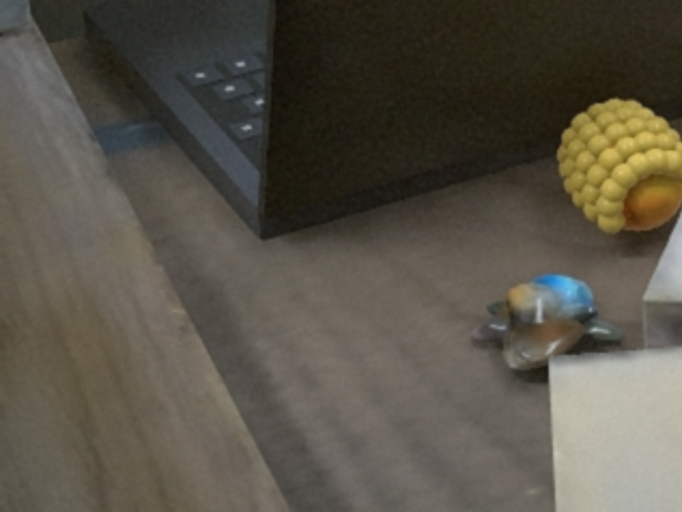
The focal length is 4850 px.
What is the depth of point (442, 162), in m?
2.299
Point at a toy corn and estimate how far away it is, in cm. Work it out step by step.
Position in the image: (635, 181)
Endpoints: (580, 208), (666, 122)
Apparent span = √((666 − 580)² + (208 − 122)²) = 122 px
True span ≈ 5.7 cm
Distance = focal length × true span ÷ apparent span = 4850 × 5.7 ÷ 122 = 226.6 cm
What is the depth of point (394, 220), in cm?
229.5
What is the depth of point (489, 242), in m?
2.276
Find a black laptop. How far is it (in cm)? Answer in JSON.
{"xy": [278, 41], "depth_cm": 218.4}
